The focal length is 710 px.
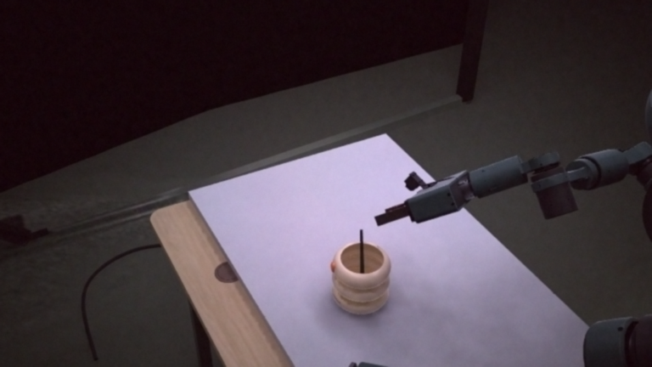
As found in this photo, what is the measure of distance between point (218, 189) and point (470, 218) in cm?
54.8

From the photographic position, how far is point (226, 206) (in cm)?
151.7

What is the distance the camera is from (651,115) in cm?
77.3

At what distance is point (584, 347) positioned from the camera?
2.077ft

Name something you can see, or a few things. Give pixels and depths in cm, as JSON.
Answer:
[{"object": "cream stacked ring pot", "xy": [359, 286], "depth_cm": 123.2}]

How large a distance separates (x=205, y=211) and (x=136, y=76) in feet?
4.395

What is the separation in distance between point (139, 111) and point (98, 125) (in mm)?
168

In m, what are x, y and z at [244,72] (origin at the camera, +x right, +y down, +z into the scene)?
(-0.339, -0.464, 2.973)

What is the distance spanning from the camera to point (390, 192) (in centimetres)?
155.9

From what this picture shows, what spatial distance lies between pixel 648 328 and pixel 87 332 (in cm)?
177.3

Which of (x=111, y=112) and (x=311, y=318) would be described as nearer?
(x=311, y=318)

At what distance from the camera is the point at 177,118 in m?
2.908

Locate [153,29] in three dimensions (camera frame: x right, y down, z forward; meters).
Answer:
(-0.639, -0.570, 2.627)

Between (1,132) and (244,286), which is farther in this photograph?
(1,132)

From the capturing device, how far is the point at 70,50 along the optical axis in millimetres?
2450

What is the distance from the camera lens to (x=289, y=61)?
3.054 m

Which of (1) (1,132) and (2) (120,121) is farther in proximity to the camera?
(2) (120,121)

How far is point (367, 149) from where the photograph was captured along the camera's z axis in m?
1.681
